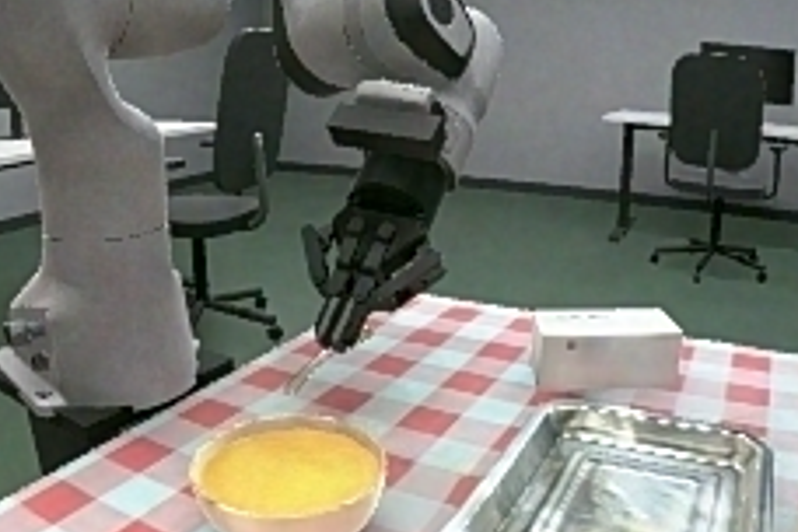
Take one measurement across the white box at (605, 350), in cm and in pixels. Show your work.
Real size: about 7.0 cm
Opposite edges: (604, 312), (606, 388)
Size in pixels = sqrt((606 - 604)^2 + (388 - 312)^2) = 76 px
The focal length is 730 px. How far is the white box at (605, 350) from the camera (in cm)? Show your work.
Depth = focal length * real size / size in pixels = 730 * 7.0 / 76 = 67.2 cm
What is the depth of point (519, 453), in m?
0.483
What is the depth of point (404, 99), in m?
0.556
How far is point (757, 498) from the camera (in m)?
0.420
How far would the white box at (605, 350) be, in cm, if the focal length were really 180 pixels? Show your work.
Depth = focal length * real size / size in pixels = 180 * 7.0 / 76 = 16.6 cm
